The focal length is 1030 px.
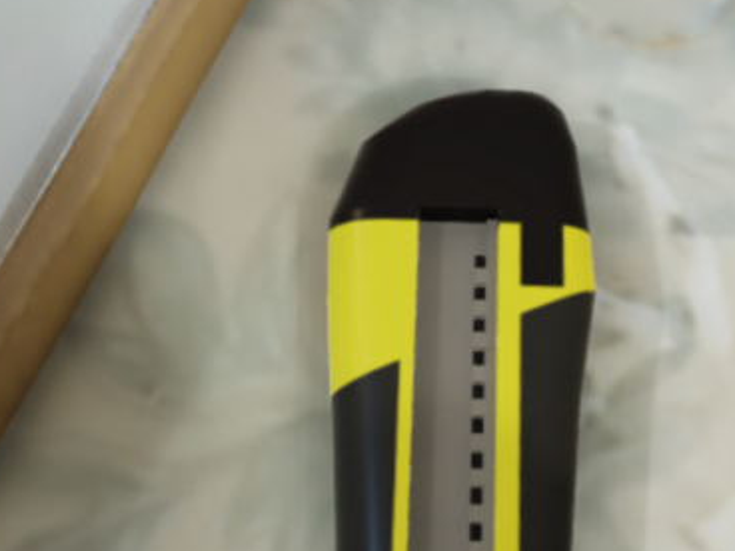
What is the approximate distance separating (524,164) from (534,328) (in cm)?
2.4

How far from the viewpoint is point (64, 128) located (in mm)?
154

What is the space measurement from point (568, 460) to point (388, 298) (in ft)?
0.104

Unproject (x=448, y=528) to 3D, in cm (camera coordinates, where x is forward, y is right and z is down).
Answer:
(13.1, 1.0, 3.3)

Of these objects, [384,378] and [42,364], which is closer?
[384,378]

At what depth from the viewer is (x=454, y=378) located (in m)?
0.138

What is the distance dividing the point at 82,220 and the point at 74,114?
1.7 centimetres

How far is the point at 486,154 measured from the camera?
0.473ft

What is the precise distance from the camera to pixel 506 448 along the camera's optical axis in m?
0.131

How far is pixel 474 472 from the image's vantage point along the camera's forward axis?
0.433ft

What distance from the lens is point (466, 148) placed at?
5.70 inches

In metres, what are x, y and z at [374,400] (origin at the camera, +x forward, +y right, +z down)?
(0.134, 0.001, 0.016)

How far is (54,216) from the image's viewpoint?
0.481ft

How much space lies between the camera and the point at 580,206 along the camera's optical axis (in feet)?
0.468

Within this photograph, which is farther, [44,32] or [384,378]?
[44,32]

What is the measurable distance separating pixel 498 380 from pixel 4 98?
0.285 feet

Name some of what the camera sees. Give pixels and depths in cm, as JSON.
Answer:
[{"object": "wooden framed white board", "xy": [112, 102], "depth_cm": 15.2}]
